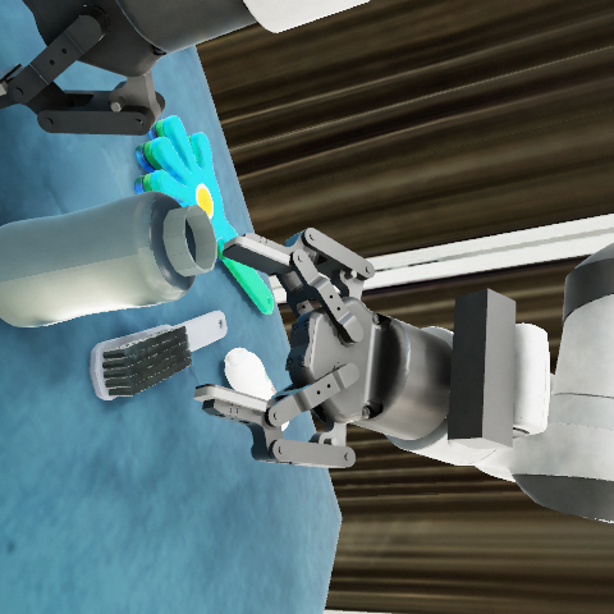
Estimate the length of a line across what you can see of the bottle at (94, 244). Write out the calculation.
Real size: about 5.5 cm
Edges: (86, 208), (109, 310)
Size in pixels = sqrt((109 - 86)^2 + (310 - 208)^2) = 105 px
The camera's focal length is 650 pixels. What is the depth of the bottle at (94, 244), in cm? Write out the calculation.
Distance from the camera = focal length * real size / size in pixels = 650 * 5.5 / 105 = 34.0 cm
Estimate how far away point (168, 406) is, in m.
0.520
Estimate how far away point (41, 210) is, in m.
0.413
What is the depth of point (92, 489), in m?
0.421
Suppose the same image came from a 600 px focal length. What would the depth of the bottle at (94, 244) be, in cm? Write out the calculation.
Distance from the camera = focal length * real size / size in pixels = 600 * 5.5 / 105 = 31.4 cm
